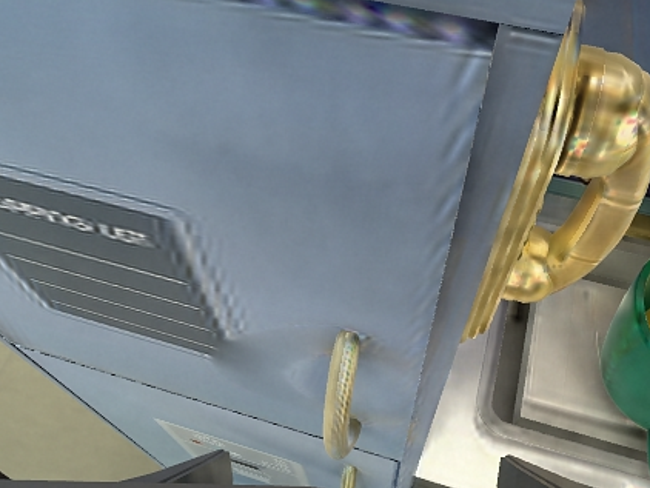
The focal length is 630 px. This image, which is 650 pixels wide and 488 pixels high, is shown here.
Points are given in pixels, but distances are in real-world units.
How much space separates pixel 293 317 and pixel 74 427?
1264 mm

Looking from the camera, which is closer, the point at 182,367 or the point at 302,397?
the point at 302,397

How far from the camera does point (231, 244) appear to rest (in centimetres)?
19.0

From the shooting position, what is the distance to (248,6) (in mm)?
107

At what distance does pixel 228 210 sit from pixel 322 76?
65 mm

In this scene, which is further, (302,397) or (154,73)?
(302,397)

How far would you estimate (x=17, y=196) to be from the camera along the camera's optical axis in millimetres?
209

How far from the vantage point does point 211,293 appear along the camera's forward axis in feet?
0.75

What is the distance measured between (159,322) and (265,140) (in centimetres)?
16.1

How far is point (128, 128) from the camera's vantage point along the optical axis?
6.02 inches

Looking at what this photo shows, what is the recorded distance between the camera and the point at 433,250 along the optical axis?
0.16 meters

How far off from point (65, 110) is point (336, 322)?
0.11 metres

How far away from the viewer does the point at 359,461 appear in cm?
40.6

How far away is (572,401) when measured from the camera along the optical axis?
409 millimetres

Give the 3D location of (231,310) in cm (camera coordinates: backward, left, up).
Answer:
(-23.8, 3.4, -2.4)

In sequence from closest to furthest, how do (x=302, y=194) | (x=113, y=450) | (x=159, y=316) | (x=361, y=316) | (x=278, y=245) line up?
(x=302, y=194), (x=278, y=245), (x=361, y=316), (x=159, y=316), (x=113, y=450)

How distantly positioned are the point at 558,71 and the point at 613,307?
0.33m

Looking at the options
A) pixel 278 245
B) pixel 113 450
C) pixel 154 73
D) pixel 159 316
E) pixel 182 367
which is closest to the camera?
pixel 154 73

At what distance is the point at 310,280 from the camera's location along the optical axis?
195mm

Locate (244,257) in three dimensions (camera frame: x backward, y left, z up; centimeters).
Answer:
(-19.5, 2.5, -0.4)

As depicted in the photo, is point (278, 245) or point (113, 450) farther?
point (113, 450)

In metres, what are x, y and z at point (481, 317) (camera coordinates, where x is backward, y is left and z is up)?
(-0.242, -0.060, -0.028)

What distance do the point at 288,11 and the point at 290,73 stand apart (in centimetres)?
1.5
